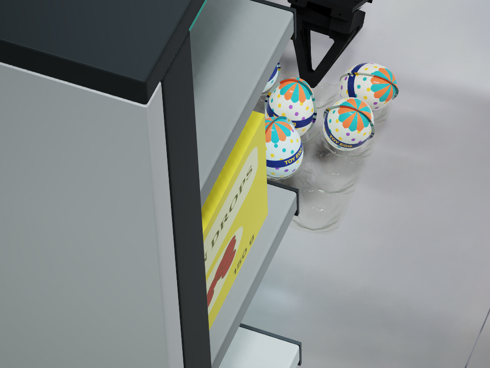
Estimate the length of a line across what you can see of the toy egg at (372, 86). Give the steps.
Actual size ≈ 5.7 cm
Endpoints: (343, 74), (396, 96)
Apparent size = √((396 - 343)² + (96 - 74)²) = 57 px
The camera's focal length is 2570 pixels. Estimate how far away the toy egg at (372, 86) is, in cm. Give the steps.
Depth = focal length × actual size / apparent size = 2570 × 5.7 / 57 = 257.0 cm
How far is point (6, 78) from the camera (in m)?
1.41
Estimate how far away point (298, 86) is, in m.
2.48
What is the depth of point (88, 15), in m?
1.39
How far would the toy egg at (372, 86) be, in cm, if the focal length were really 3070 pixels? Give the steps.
Depth = focal length × actual size / apparent size = 3070 × 5.7 / 57 = 307.0 cm
